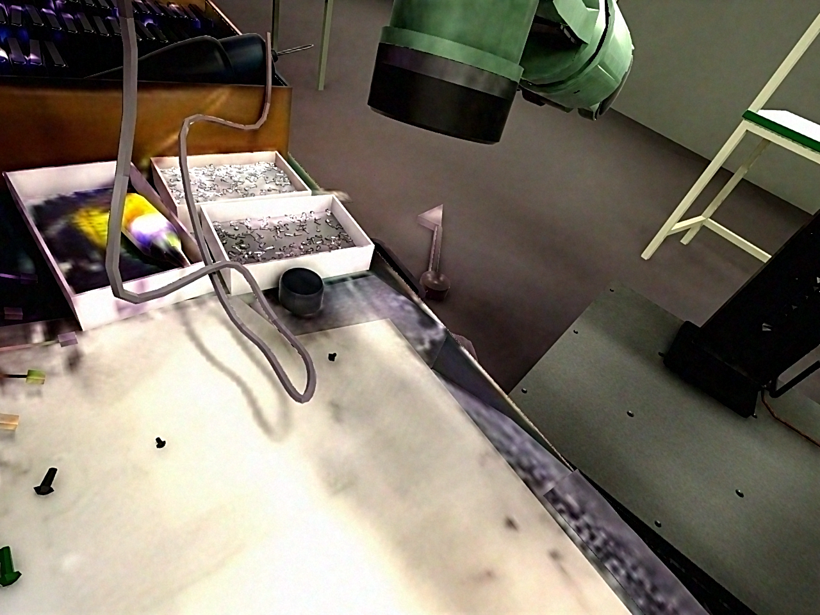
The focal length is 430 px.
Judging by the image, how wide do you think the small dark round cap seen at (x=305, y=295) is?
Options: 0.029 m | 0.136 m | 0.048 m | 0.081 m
0.029 m

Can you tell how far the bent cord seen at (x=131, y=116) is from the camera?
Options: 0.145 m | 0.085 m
0.145 m

